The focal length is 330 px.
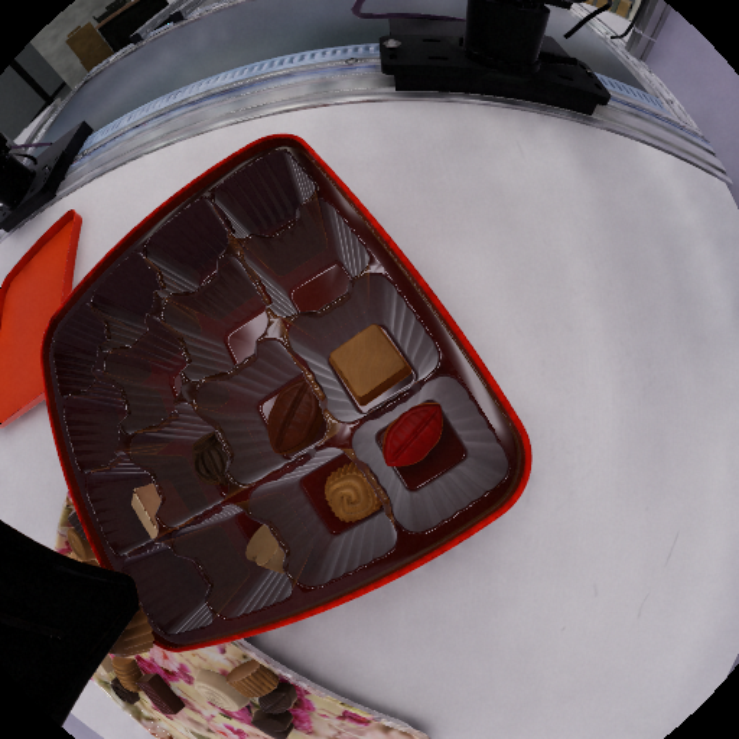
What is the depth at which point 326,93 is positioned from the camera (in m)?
0.200

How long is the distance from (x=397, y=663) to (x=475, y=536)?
90mm

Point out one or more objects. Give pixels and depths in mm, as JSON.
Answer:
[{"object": "caramel square chocolate", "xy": [365, 352], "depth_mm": 139}, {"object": "small fluted caramel chocolate", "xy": [240, 679], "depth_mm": 111}, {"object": "red chocolate box", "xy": [436, 303], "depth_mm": 98}, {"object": "dark heart chocolate", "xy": [274, 723], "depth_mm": 107}]

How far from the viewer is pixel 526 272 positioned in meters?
0.158

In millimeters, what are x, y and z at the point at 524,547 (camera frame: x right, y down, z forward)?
(78, 90, 134)

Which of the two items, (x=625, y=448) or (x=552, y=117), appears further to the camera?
(x=552, y=117)

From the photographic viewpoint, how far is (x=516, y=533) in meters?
0.136

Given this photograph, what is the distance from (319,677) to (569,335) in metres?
0.242

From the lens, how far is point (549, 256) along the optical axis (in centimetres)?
15.9

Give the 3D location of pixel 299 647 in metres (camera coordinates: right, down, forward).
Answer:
(-0.040, 0.157, 0.134)

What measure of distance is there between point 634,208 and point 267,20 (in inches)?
21.95

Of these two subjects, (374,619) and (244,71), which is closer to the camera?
(374,619)

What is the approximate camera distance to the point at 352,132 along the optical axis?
18.7 centimetres

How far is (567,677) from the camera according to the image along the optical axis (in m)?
0.111

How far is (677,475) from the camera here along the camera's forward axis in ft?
0.421

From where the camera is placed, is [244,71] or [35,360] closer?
[35,360]

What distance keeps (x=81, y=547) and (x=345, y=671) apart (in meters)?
0.187

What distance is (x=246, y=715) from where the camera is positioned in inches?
4.72
